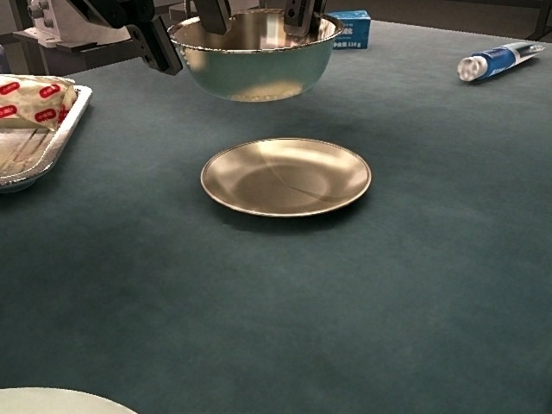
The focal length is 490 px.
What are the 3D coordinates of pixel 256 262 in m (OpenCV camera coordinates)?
(-0.013, 0.036, 0.316)

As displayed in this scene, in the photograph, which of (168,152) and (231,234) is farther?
(168,152)

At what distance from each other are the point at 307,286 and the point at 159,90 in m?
0.42

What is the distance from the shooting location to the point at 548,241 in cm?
33.0

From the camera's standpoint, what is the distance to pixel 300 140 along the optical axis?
1.464 ft

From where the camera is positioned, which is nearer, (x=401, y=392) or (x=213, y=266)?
(x=401, y=392)

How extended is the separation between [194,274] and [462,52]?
63.8cm

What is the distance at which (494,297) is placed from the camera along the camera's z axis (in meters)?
0.28

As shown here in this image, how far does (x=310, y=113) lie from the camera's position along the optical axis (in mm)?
545

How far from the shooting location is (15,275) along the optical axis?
1.012 ft

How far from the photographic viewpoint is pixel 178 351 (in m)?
0.25

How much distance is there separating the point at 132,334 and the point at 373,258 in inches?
6.07

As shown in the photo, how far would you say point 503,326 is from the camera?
264 millimetres

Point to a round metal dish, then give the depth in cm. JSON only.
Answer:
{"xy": [290, 178], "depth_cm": 41.1}

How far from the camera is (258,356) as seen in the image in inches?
9.80

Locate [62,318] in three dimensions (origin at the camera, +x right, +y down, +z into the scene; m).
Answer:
(-0.120, 0.063, 0.275)

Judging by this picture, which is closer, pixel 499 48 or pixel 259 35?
pixel 259 35

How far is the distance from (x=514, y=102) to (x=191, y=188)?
395 millimetres
